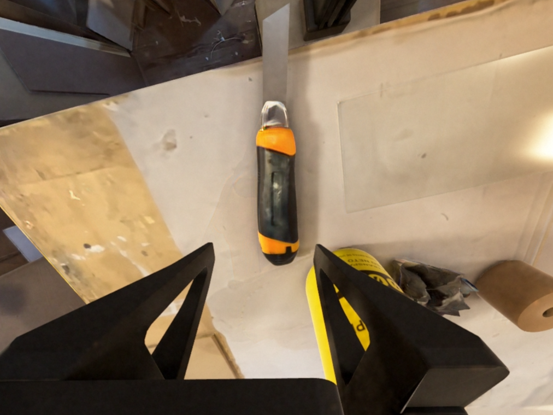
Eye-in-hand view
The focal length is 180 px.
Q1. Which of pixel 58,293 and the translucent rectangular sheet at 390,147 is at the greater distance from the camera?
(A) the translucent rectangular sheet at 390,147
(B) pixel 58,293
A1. B

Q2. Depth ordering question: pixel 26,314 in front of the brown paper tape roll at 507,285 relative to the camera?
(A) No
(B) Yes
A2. A

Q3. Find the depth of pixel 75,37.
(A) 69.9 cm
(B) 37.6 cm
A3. A

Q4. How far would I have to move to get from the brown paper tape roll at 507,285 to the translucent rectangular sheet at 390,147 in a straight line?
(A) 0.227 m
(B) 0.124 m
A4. A

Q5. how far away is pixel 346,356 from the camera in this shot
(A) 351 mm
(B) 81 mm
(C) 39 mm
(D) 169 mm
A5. B

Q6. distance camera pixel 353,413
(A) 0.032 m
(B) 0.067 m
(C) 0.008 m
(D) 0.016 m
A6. B

